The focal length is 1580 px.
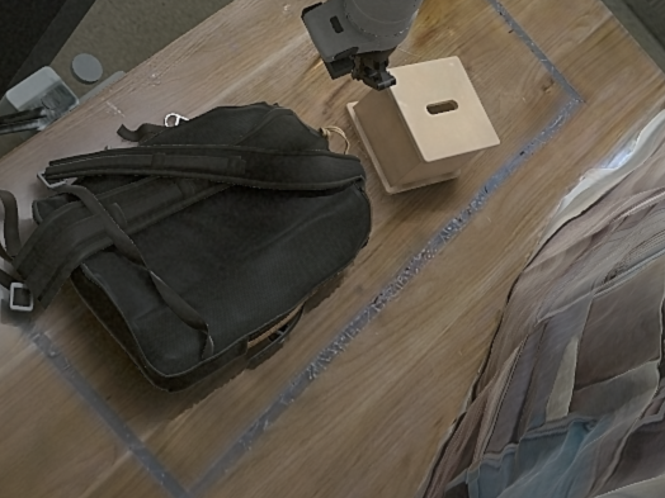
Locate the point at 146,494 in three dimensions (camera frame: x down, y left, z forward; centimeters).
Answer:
(29.4, 22.2, 190.6)

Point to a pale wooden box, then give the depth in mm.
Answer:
(418,159), 2223 mm

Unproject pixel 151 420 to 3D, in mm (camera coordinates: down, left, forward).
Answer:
(210, 221, 1951)

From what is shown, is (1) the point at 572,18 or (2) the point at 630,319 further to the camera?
(1) the point at 572,18

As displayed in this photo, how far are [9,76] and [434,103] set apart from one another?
98.5cm

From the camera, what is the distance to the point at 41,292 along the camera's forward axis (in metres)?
1.90

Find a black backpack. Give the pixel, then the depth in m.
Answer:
(230, 250), 2.046 m

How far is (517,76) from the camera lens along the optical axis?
8.298 ft

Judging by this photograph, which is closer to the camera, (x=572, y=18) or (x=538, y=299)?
(x=538, y=299)

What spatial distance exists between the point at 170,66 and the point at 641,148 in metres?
0.84

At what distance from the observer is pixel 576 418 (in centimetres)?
168.3

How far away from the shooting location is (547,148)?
2.50 m

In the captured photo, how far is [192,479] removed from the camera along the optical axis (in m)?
1.94

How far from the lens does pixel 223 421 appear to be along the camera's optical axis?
2.00 meters

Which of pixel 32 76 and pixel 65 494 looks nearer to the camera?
pixel 65 494

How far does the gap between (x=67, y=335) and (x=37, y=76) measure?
85.3 centimetres

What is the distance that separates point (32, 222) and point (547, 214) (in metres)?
0.84

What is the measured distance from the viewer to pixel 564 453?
165.9 centimetres

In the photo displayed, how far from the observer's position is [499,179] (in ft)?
7.92
